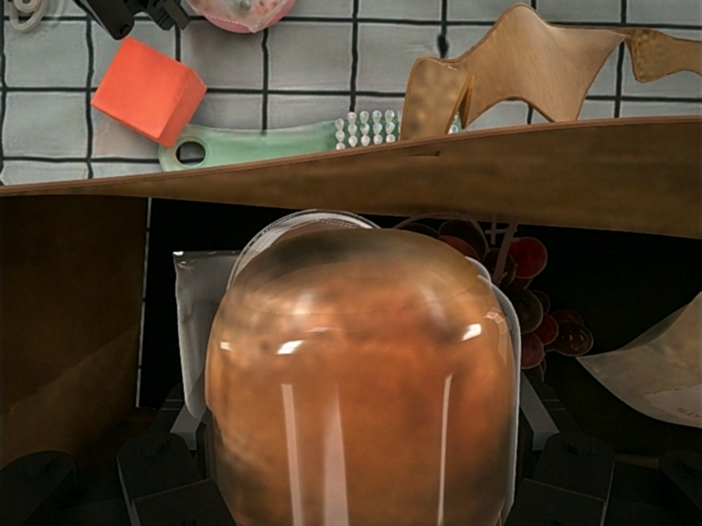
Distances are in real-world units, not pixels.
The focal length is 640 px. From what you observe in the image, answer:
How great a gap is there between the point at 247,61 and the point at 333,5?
0.055 m

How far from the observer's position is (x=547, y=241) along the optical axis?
0.347 meters

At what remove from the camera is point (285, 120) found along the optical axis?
34.9 centimetres

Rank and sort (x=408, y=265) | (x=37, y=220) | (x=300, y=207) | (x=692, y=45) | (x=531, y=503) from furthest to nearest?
1. (x=300, y=207)
2. (x=37, y=220)
3. (x=692, y=45)
4. (x=408, y=265)
5. (x=531, y=503)

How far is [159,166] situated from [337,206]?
0.135m

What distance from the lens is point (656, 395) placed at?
0.321 meters

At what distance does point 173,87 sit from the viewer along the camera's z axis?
313mm

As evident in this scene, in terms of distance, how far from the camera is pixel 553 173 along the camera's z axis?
14.5 cm

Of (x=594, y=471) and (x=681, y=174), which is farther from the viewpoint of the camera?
(x=681, y=174)

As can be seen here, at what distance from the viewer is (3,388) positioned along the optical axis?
0.544 ft

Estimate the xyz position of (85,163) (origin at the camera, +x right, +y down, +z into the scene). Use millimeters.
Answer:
(-146, -55, 351)

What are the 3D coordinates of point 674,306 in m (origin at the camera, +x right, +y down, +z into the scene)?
(0.176, 0.024, 0.347)

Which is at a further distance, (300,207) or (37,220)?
(300,207)

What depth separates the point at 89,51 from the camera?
1.142 feet

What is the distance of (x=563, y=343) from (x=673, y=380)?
5.6 cm

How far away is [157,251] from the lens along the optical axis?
349mm

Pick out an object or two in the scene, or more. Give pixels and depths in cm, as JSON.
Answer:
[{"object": "white coiled cord", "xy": [23, 27], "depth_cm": 34.4}, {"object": "orange cube block", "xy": [127, 87], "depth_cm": 31.3}]

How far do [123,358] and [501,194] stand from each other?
19.0cm
